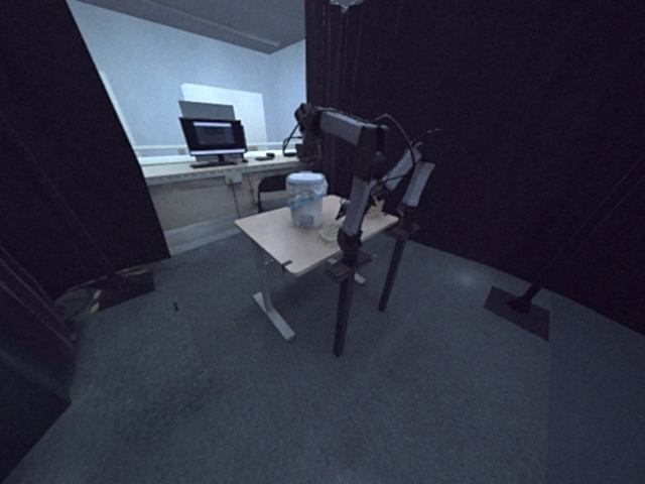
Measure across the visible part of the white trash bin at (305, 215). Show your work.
Actual size ≈ 16.4 cm
Edges: (290, 212), (321, 212)
Apparent size = 321 - 290 = 31 px
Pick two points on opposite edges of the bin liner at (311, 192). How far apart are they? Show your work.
Actual size ≈ 19.7 cm
Edges: (286, 194), (326, 191)
Apparent size = √((326 - 286)² + (194 - 191)²) = 40 px
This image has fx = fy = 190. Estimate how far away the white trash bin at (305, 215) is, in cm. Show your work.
Distance from the camera = focal length · actual size / apparent size = 190 · 16.4 / 31 = 100.5 cm
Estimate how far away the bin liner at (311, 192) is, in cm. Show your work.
Distance from the camera = focal length · actual size / apparent size = 190 · 19.7 / 40 = 93.6 cm
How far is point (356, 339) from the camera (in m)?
1.162
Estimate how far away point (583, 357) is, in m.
1.117
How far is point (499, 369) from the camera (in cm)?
104.2
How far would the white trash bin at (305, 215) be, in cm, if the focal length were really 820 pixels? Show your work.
Distance from the camera = focal length · actual size / apparent size = 820 · 16.4 / 31 = 433.8 cm
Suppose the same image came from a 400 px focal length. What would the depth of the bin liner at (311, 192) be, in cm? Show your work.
Distance from the camera = focal length · actual size / apparent size = 400 · 19.7 / 40 = 197.0 cm
